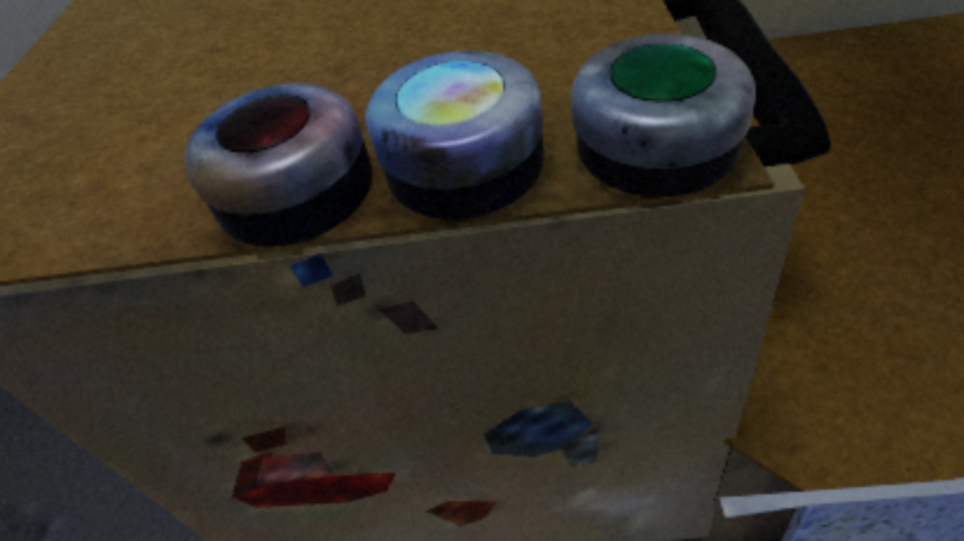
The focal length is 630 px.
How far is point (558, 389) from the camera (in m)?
0.347
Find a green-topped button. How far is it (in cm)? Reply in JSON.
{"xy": [618, 120], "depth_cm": 23.3}
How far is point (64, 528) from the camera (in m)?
1.471
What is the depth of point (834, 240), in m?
0.499
